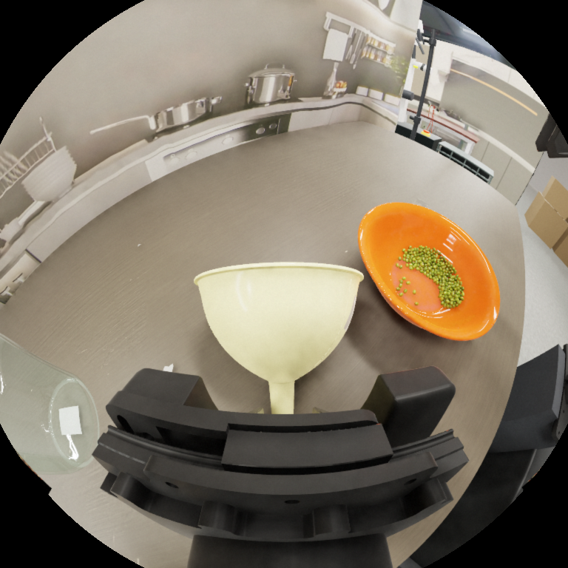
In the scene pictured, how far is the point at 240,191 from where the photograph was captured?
0.332m

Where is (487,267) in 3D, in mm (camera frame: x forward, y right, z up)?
(171, 232, 19)

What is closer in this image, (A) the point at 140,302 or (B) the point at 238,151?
(A) the point at 140,302

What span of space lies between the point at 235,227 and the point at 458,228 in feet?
0.957

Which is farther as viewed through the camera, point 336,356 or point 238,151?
point 238,151

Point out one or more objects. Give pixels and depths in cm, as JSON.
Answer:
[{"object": "orange red bowl", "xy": [376, 226], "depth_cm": 21.4}, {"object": "funnel", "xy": [277, 302], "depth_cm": 10.2}]

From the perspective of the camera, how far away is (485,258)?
176 mm

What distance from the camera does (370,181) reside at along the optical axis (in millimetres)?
359

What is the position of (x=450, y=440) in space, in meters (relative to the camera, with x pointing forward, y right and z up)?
(0.028, 0.036, -0.034)

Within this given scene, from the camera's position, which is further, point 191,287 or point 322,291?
point 191,287

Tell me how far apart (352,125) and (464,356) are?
81.4 cm

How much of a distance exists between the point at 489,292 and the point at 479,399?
114 millimetres

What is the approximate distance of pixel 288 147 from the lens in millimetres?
452

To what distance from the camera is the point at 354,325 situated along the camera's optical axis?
0.198 metres

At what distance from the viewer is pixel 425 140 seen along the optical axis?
1.211 meters

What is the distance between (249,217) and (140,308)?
0.605ft

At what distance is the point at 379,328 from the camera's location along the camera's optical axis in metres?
0.195

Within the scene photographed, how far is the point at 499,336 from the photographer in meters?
0.177
